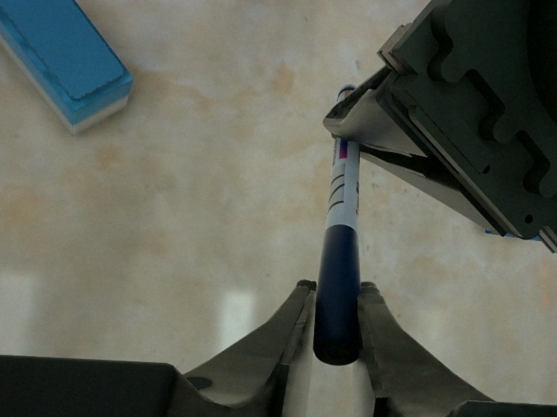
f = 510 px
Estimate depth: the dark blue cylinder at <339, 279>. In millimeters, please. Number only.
130
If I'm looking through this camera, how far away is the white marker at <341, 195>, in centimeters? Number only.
16.0
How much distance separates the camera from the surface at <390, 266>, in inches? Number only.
12.6
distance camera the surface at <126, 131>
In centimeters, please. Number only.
27.3
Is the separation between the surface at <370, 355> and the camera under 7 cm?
no
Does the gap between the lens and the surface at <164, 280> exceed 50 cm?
no
